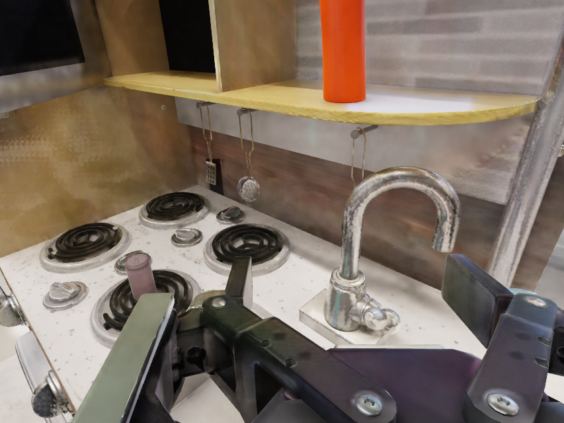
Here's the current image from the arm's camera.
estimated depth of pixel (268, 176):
596 millimetres
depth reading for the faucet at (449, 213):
299 millimetres
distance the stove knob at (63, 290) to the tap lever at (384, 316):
393 millimetres
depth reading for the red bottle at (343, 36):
266 millimetres
